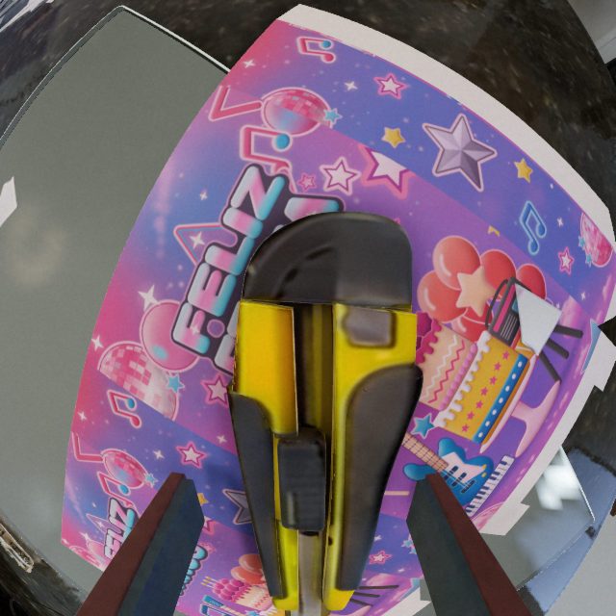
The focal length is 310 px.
(1) How big is the gap between the gripper tips and the grey cutting board at (102, 90)?
[1] 43 in [2] 23 in [3] 6 in [4] 12 in
Solution: 3
(2) How big is the gap between the gripper tips and the spot at pixel (312, 157)?
[1] 12 in [2] 4 in [3] 7 in
Solution: 2
(3) How big is the gap between the gripper tips and the spot at pixel (188, 336) in inches? A rough figure will do.
Solution: 2 in
(4) How big is the gap between the gripper tips and the spot at pixel (171, 386)?
[1] 1 in [2] 2 in [3] 9 in [4] 4 in
Solution: 2
